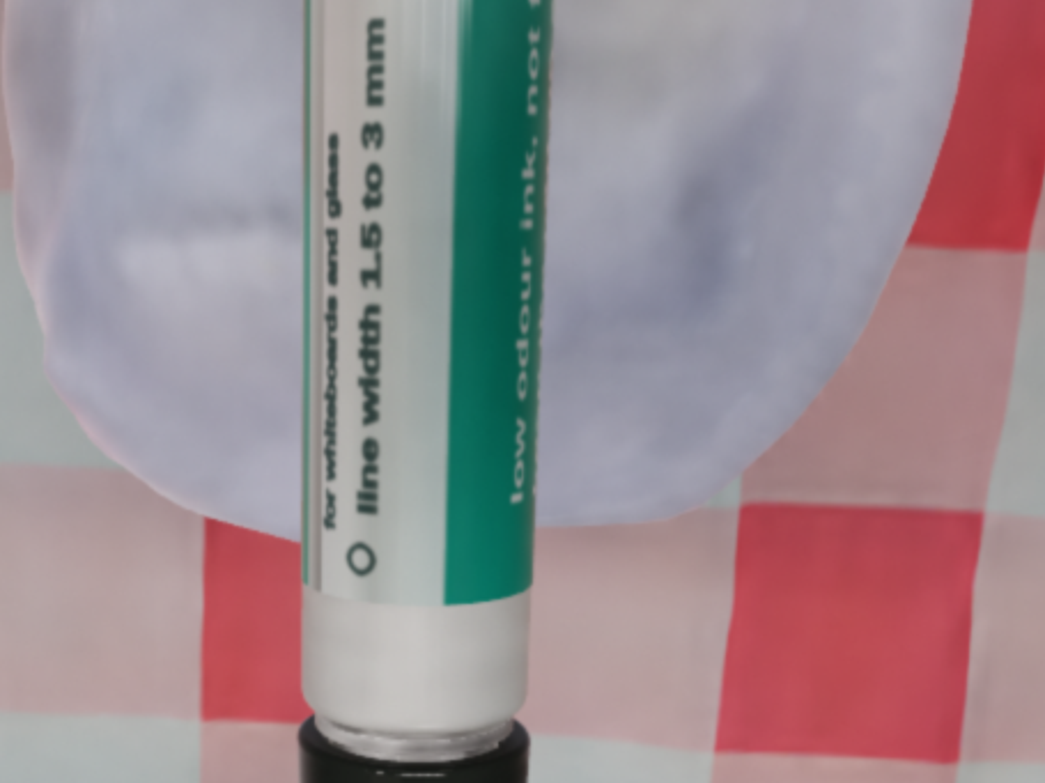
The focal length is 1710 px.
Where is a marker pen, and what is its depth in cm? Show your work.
Location: (430, 474)
Edges: (301, 318), (541, 320)
Size in the image = sqrt((541 - 301)**2 + (320 - 318)**2) = 240 px
Physical size ~ 1.5 cm
Distance from the camera = focal length * physical size / size in the image = 1710 * 1.5 / 240 = 10.7 cm
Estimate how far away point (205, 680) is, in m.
0.277
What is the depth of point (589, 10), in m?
0.144
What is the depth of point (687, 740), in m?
0.278
